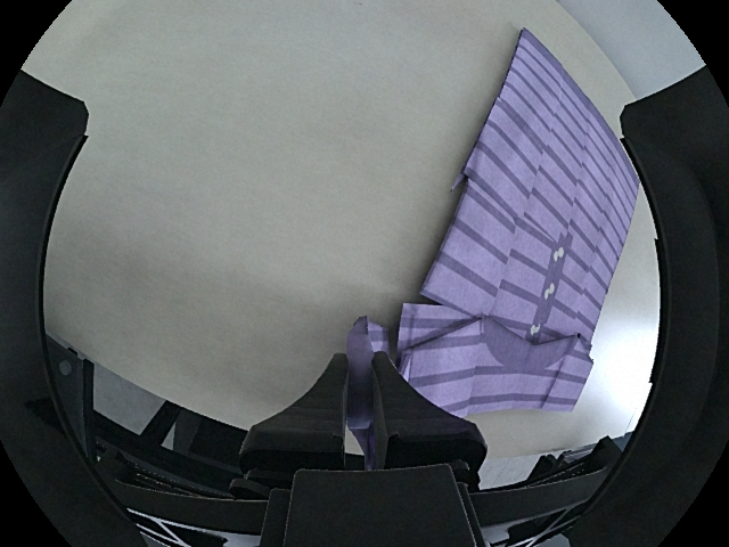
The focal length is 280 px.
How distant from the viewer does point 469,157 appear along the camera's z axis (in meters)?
0.179

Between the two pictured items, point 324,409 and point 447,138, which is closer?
point 324,409

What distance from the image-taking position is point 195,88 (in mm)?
130

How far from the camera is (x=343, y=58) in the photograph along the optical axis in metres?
0.154

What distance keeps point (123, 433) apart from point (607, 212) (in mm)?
562

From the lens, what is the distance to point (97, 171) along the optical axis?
0.116m

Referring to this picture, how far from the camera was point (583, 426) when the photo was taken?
272 mm

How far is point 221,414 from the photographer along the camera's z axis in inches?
5.94

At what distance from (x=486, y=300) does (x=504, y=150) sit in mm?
117

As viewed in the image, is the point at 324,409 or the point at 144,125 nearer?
the point at 324,409

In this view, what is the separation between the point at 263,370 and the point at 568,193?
30.2 cm

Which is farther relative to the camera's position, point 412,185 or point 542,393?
point 542,393

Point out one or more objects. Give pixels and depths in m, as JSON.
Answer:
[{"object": "striped purple garment", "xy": [543, 131], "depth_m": 0.196}]

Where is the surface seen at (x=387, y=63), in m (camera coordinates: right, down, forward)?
(0.017, -0.155, 0.162)

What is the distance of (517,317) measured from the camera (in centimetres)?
19.9

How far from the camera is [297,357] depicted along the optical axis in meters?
0.162

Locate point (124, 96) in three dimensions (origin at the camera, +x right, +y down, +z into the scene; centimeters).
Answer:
(-17.2, -12.7, 11.4)

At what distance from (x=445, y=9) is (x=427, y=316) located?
0.283m
